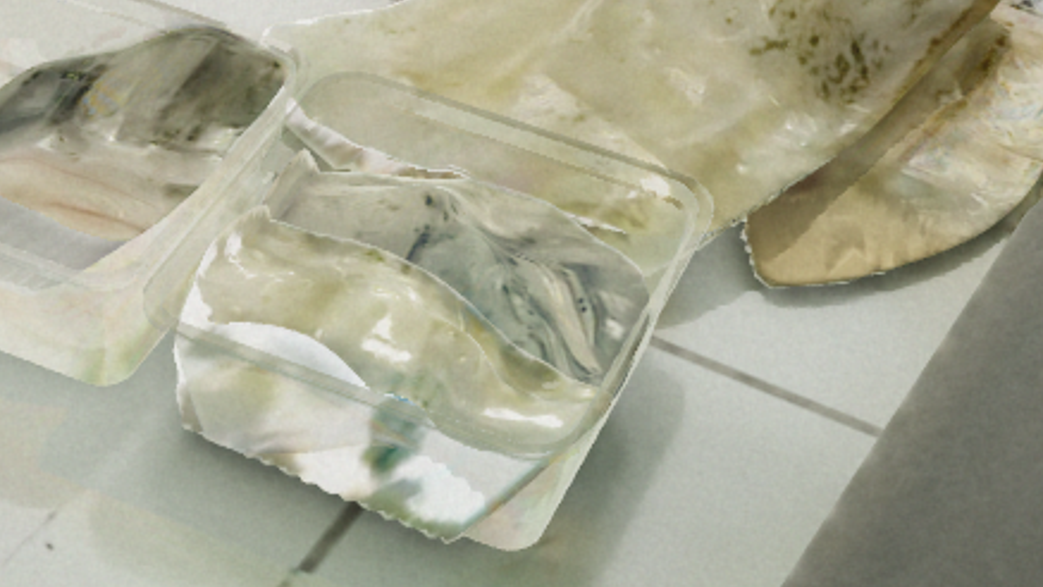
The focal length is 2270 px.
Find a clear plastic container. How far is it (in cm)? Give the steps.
Position in the image: (294, 406)
Edges: (203, 216), (629, 376)
Span in pixels = √((629 - 203)² + (376 - 216)²) = 455 px
Actual span ≈ 17.3 cm
Distance from the camera = focal length × actual span / span in pixels = 2270 × 17.3 / 455 = 86.3 cm
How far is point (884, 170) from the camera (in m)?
0.99
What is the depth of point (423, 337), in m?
0.80
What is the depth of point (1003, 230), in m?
0.98
